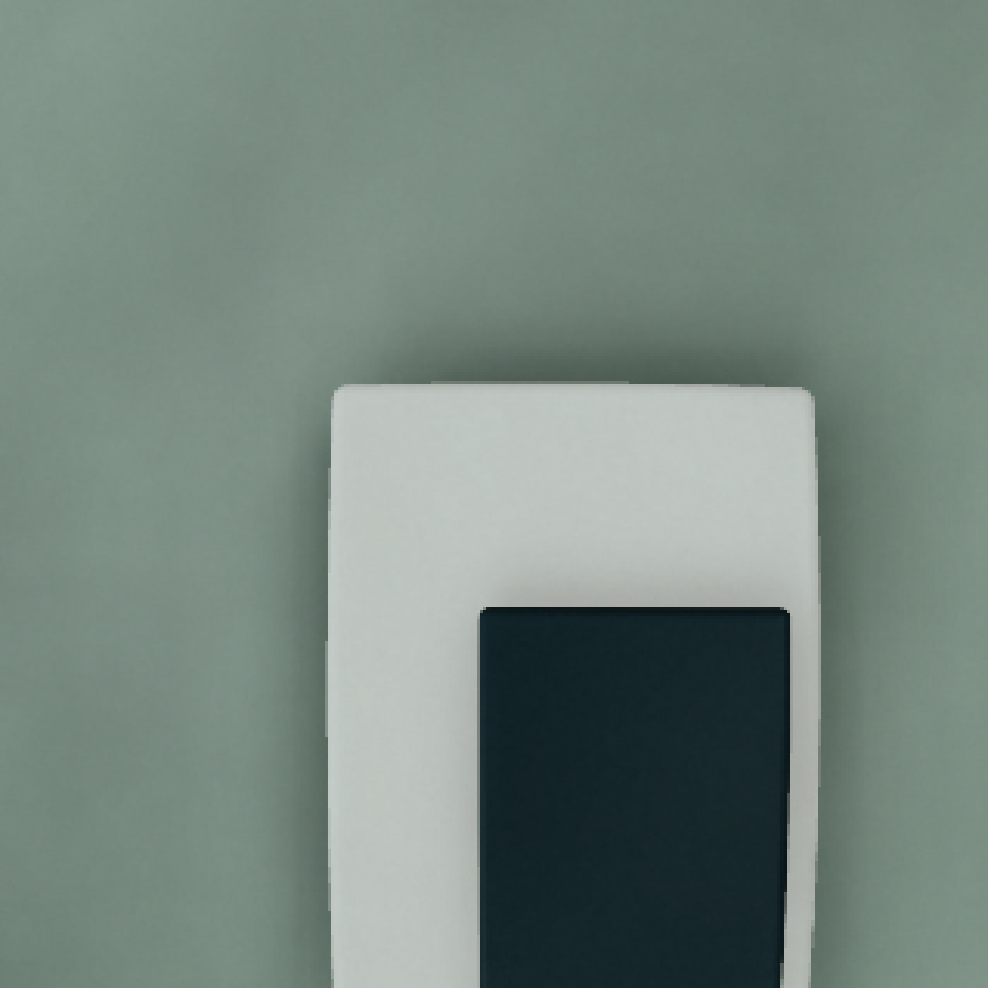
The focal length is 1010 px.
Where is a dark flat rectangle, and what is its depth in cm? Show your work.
Position in the image: (686, 943)
Endpoints: (476, 839), (785, 839)
Size in the image = 785 - 476 = 309 px
True size ≈ 4.0 cm
Distance from the camera = focal length · true size / size in the image = 1010 · 4.0 / 309 = 13.1 cm
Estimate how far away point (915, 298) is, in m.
0.16
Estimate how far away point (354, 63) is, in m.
0.16
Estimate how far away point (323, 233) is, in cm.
16.0
